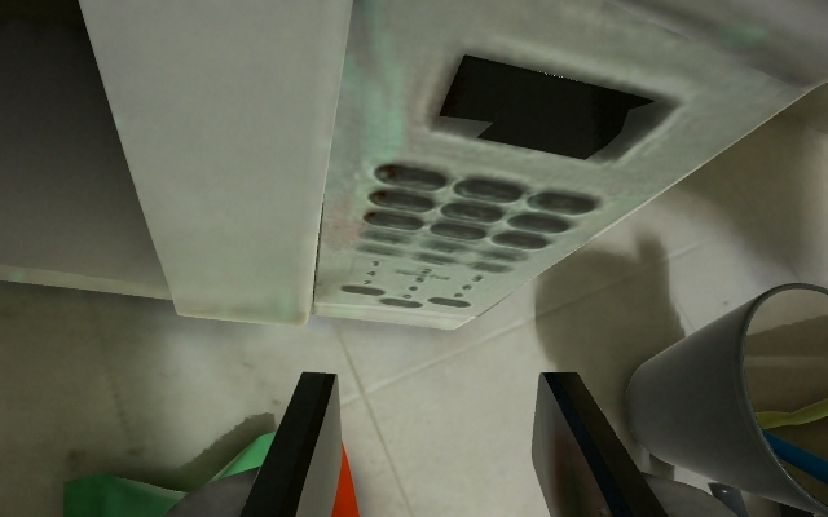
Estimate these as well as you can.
Q1. Distance the end effector must still advance to draw level with the green spoon at (x=774, y=420)?
A1. about 0.115 m

Q2. Where do I need to move, side to side and up and down, to be pointing at the green spoon at (x=774, y=420)?
A2. right 0.174 m, down 0.092 m

Q3. How far is pixel (x=628, y=181) from the fingertips, broken down into sideways, up-down and forward-back?
A3. right 0.042 m, up 0.043 m, forward 0.021 m

